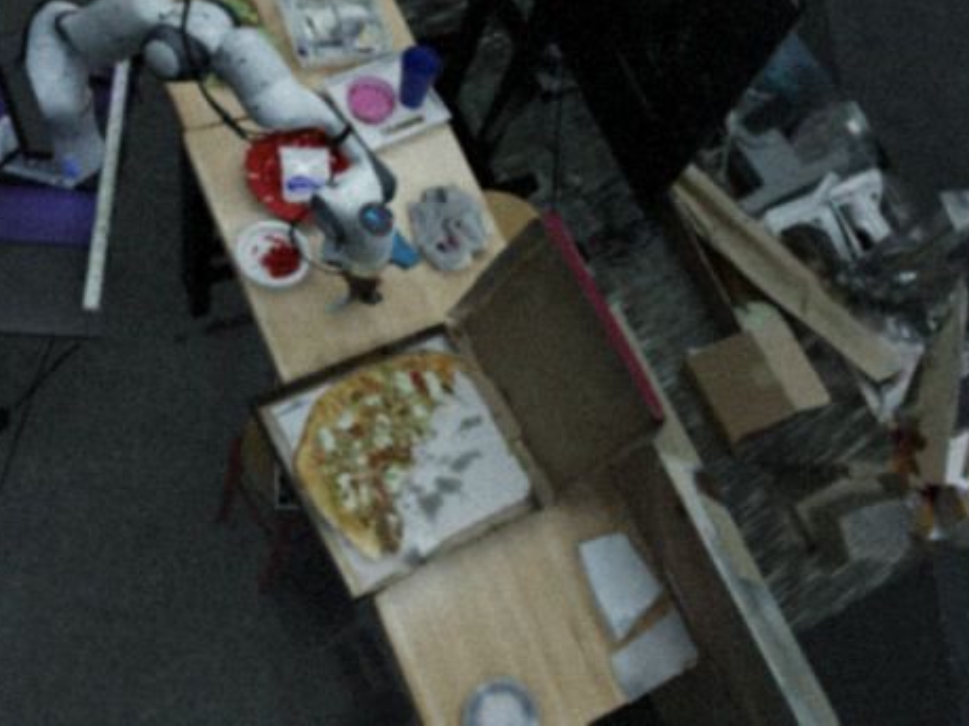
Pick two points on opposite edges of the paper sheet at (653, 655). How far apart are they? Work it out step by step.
True size ≈ 18.6 cm
Opposite edges: (618, 679), (687, 633)
Size in the image = √((687 - 618)² + (679 - 633)²) = 83 px
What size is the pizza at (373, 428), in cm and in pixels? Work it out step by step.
True size ≈ 39.8 cm
Opposite edges: (335, 529), (401, 356)
Size in the image = √((401 - 335)² + (529 - 356)²) = 185 px
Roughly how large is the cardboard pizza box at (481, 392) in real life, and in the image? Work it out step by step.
True size ≈ 75.3 cm
Opposite edges: (293, 495), (615, 320)
Size in the image = √((615 - 293)² + (495 - 320)²) = 366 px
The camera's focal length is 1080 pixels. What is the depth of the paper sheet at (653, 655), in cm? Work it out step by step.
Depth = focal length × true size / size in the image = 1080 × 18.6 / 83 = 242.0 cm
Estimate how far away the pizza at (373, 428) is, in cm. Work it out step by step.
Depth = focal length × true size / size in the image = 1080 × 39.8 / 185 = 232.3 cm
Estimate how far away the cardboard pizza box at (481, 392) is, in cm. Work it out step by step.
Depth = focal length × true size / size in the image = 1080 × 75.3 / 366 = 222.2 cm
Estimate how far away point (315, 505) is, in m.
2.176
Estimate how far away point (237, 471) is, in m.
2.670
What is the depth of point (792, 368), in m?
3.512
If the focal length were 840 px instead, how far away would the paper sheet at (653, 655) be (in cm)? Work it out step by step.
Depth = focal length × true size / size in the image = 840 × 18.6 / 83 = 188.2 cm
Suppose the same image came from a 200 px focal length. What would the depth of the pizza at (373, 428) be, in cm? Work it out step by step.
Depth = focal length × true size / size in the image = 200 × 39.8 / 185 = 43.0 cm
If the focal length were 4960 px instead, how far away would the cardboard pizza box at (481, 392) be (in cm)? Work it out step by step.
Depth = focal length × true size / size in the image = 4960 × 75.3 / 366 = 1020.5 cm
